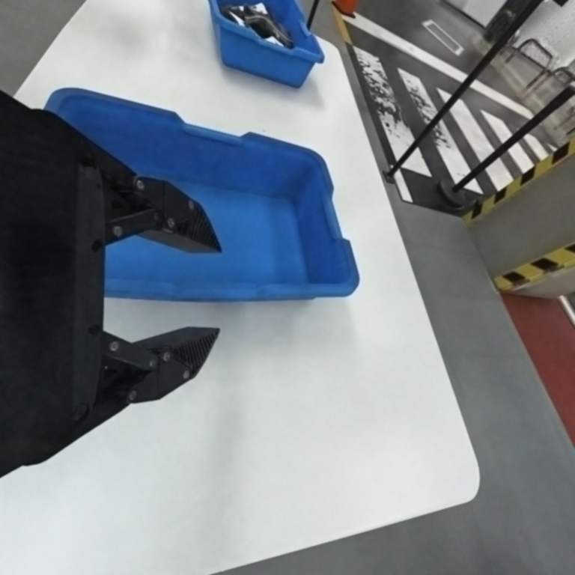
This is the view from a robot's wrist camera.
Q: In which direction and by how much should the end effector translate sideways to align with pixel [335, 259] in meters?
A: Right by 0.103 m.
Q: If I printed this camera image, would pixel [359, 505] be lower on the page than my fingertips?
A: Yes.
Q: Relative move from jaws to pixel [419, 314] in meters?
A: Right by 0.245 m, down by 0.037 m, forward by 0.258 m.
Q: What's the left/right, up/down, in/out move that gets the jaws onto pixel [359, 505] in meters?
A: Right by 0.125 m, down by 0.220 m, forward by 0.086 m.
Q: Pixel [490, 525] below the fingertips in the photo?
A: Yes.
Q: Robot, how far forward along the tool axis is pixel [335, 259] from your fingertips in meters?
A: 0.137 m.
